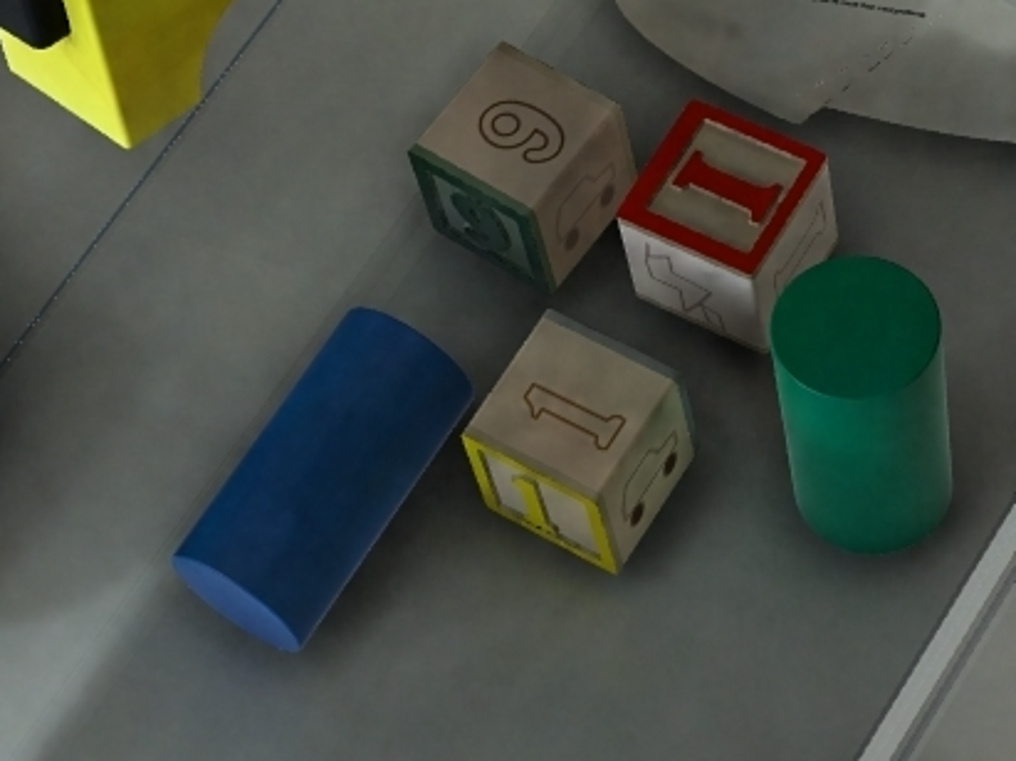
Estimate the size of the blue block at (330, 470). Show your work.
Physical size: about 6.4 cm
Opposite edges: (226, 617), (425, 338)
Apparent size = sqrt((425 - 226)^2 + (617 - 338)^2) = 343 px
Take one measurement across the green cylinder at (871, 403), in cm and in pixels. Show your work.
Physical size: about 2.8 cm
Opposite edges: (781, 410), (946, 398)
Apparent size = sqrt((946 - 781)^2 + (410 - 398)^2) = 165 px
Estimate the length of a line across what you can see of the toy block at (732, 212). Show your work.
Physical size: about 4.1 cm
Opposite edges: (684, 318), (770, 131)
Apparent size = sqrt((770 - 684)^2 + (318 - 131)^2) = 206 px
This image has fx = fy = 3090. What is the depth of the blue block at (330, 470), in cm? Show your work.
Distance = focal length * physical size / apparent size = 3090 * 6.4 / 343 = 57.7 cm
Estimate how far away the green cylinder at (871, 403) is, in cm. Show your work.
Distance = focal length * physical size / apparent size = 3090 * 2.8 / 165 = 52.4 cm
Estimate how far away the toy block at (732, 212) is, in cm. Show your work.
Distance = focal length * physical size / apparent size = 3090 * 4.1 / 206 = 61.5 cm
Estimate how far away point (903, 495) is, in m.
0.545
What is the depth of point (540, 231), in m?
0.592
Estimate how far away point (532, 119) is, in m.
0.598
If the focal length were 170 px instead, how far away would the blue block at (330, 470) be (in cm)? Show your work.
Distance = focal length * physical size / apparent size = 170 * 6.4 / 343 = 3.2 cm
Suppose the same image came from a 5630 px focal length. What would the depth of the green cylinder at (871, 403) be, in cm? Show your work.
Distance = focal length * physical size / apparent size = 5630 * 2.8 / 165 = 95.5 cm
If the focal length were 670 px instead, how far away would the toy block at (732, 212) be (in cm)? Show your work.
Distance = focal length * physical size / apparent size = 670 * 4.1 / 206 = 13.3 cm
